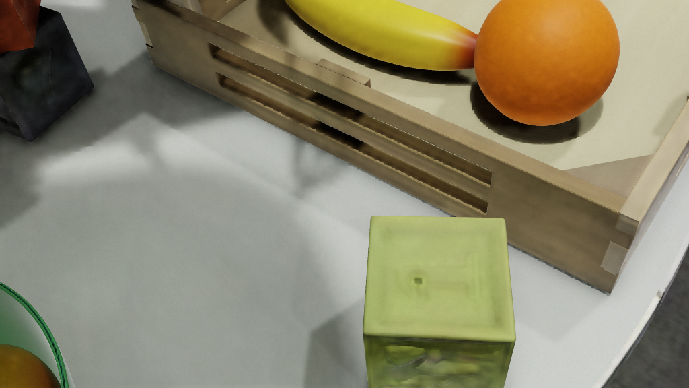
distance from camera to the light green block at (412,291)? About 9.8in
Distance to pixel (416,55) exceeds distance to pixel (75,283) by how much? About 2.0in
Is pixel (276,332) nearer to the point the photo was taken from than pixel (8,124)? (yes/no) Yes
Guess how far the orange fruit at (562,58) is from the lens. About 12.3in
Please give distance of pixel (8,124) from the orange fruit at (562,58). About 12.0in
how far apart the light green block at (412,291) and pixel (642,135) About 7.1in
